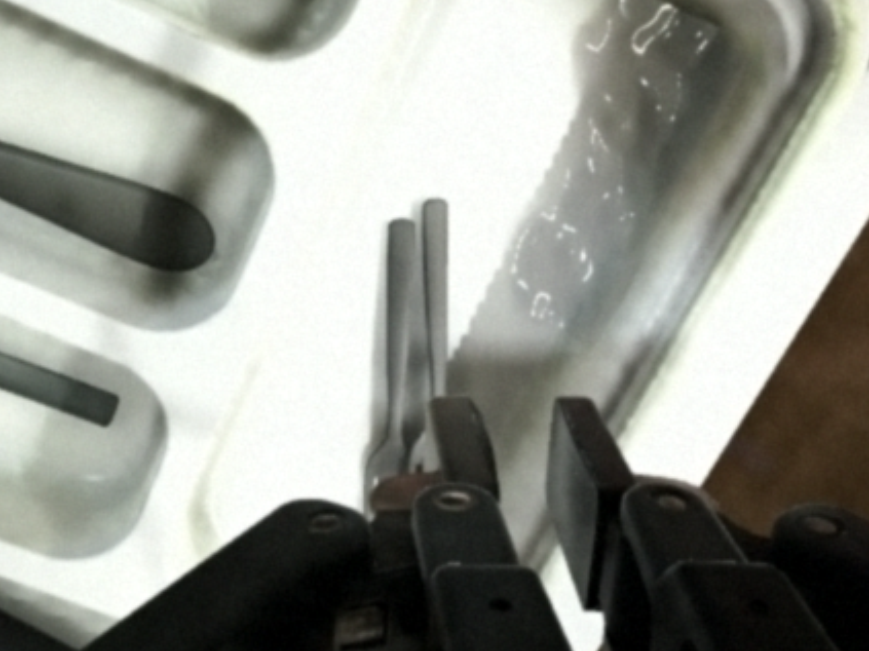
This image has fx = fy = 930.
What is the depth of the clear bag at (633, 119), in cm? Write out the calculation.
Actual size ≈ 8.2 cm
Edges: (526, 313), (692, 15)
Size in pixels = √((692 - 526)² + (313 - 15)²) = 341 px
Distance = focal length × actual size / size in pixels = 930 × 8.2 / 341 = 22.4 cm
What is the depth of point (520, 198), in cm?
24.0
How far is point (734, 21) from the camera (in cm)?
21.5
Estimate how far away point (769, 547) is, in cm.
12.5
